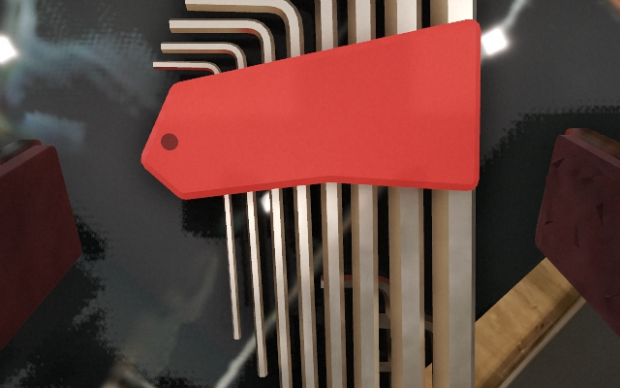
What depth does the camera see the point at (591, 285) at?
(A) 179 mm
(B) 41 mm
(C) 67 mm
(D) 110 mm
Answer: (C) 67 mm
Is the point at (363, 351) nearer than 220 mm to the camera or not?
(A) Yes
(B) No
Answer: (A) Yes
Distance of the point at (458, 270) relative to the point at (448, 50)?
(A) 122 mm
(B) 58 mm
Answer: (B) 58 mm
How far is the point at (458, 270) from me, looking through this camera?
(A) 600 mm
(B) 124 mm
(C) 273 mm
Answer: (B) 124 mm
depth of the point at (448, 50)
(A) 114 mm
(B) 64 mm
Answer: (A) 114 mm
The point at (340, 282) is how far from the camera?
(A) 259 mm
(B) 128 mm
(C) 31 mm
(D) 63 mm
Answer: (B) 128 mm
